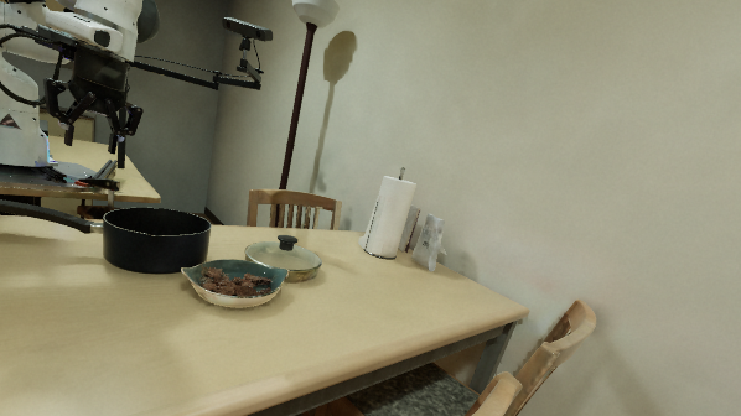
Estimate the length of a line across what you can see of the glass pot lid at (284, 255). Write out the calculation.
True span: about 18.3 cm
Edges: (259, 242), (317, 274)
Span in the image = sqrt((317 - 259)^2 + (274 - 242)^2) = 66 px
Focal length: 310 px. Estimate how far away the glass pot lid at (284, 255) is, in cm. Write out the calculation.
Distance = focal length * true span / span in the image = 310 * 18.3 / 66 = 86.0 cm
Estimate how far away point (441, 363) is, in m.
1.26
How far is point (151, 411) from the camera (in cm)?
35.5
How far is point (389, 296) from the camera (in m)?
0.82
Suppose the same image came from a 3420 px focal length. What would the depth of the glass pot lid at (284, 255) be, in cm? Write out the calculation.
Distance = focal length * true span / span in the image = 3420 * 18.3 / 66 = 948.3 cm
